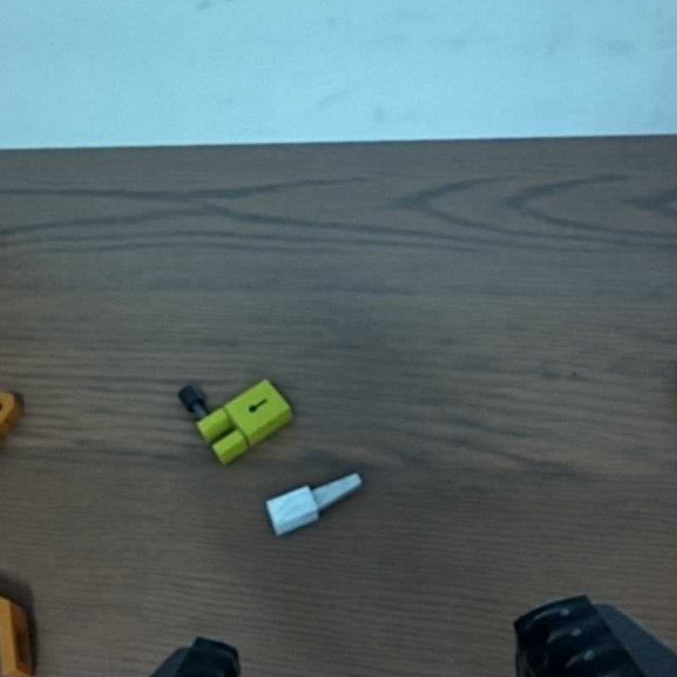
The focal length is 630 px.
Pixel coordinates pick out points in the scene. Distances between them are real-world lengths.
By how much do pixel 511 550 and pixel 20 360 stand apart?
1.256ft

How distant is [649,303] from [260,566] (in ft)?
1.088

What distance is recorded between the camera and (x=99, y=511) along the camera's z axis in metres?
0.403

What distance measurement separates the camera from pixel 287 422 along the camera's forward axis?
43.0 cm

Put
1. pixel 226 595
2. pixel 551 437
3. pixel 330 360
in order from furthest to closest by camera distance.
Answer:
1. pixel 330 360
2. pixel 551 437
3. pixel 226 595

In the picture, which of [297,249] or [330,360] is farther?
[297,249]

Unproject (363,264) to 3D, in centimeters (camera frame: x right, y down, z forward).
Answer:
(2.1, -6.2, 52.0)

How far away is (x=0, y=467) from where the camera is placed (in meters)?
0.431

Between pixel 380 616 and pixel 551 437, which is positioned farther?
pixel 551 437

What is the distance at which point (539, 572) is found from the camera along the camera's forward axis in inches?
13.85

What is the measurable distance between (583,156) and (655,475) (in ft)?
1.074

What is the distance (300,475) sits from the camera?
404 mm

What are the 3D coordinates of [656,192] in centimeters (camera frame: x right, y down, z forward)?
(27.8, -12.8, 54.0)

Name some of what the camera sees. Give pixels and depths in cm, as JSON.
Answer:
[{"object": "block", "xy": [294, 516], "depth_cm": 37.1}, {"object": "lock", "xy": [256, 413], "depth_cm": 42.0}]

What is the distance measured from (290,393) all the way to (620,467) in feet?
0.716

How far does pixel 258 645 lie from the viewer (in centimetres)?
34.3

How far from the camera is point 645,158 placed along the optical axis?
57.2cm

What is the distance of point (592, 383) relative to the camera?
42.5 centimetres
